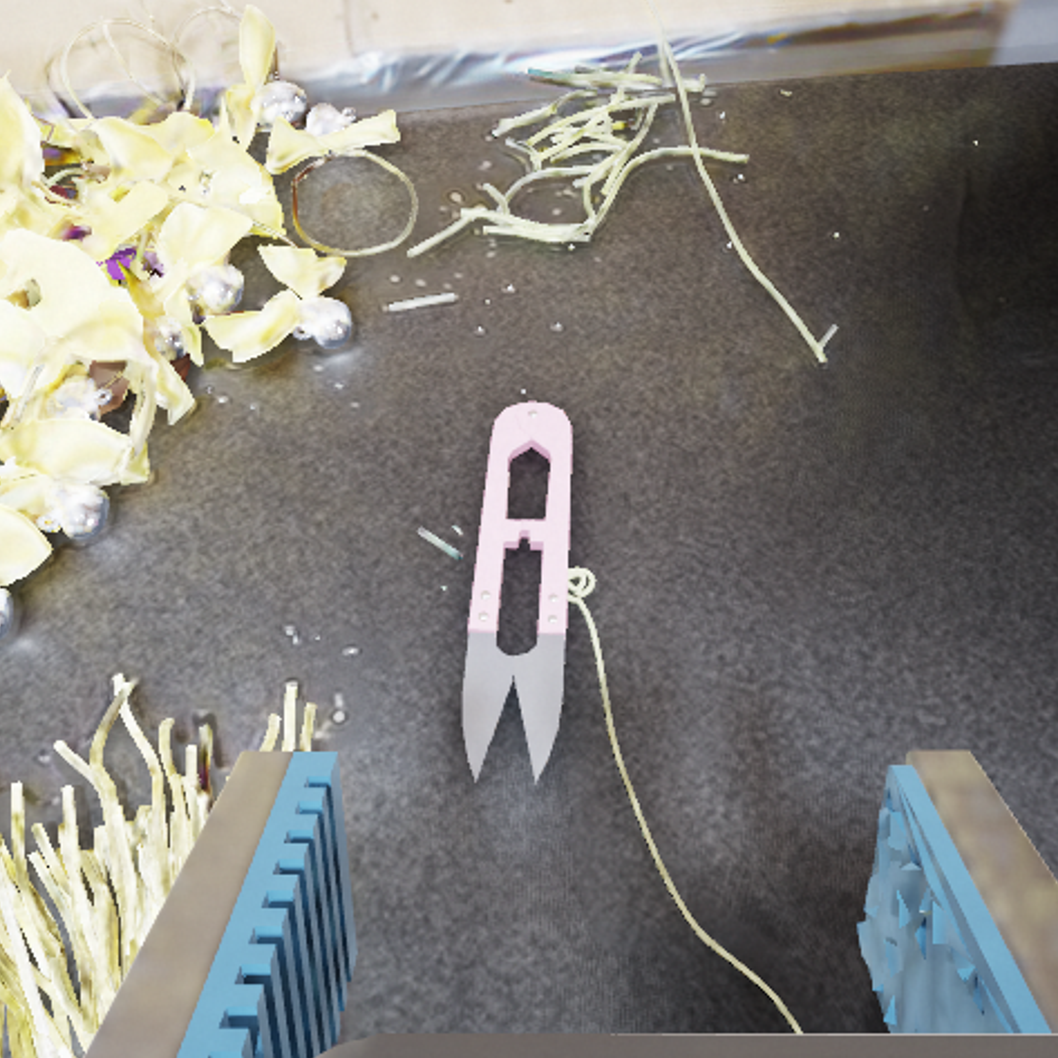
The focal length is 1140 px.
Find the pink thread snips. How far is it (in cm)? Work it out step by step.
Position in the image: (533, 421)
Opposite edges: (472, 589), (567, 594)
Span in pixels = √((567 − 472)² + (594 − 589)²) = 95 px
Real span ≈ 2.4 cm
Distance = focal length × real span ÷ span in pixels = 1140 × 2.4 ÷ 95 = 28.8 cm
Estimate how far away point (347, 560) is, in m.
0.297
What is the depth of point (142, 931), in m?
0.250
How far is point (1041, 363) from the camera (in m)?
0.328
